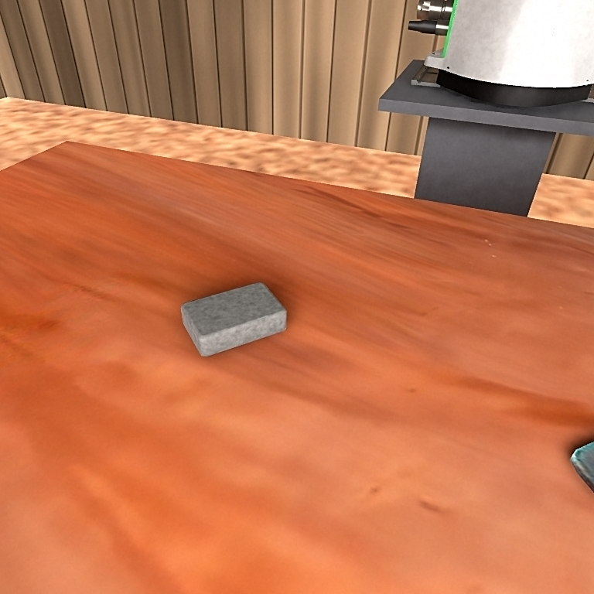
**Question:** How far does the camera sit from the grey sanding sponge @ [210, 313] (centimetres)? Answer in JSON.
**Answer:** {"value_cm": 21}

**Question:** For this image, determine the depth of the spot at pixel [510, 11]. (in centimetres) Answer in JSON.
**Answer:** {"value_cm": 43}

**Question:** Is the spot at pixel [564, 11] more in the foreground than the spot at pixel [225, 349]? Answer in JSON.
**Answer:** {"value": false}

**Question:** Now determine: the spot at pixel [411, 72] or the spot at pixel [254, 321], which is farther from the camera? Answer in JSON.
**Answer:** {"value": "spot at pixel [411, 72]"}

**Question:** what depth is the spot at pixel [196, 301] at
(in centimetres) Answer in JSON.
**Answer:** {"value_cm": 22}

**Question:** Report the point-to-point distance between the spot at pixel [564, 11] and the grey sanding sponge @ [210, 313]. (in centimetres) Answer in JSON.
**Answer:** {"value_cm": 43}

**Question:** How far back from the lens is the spot at pixel [217, 310] (centimetres)? Answer in JSON.
**Answer:** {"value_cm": 21}

**Question:** For the log: distance between the spot at pixel [254, 321] and the spot at pixel [225, 349] (centimetres)? Answer in JSON.
**Answer:** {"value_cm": 2}

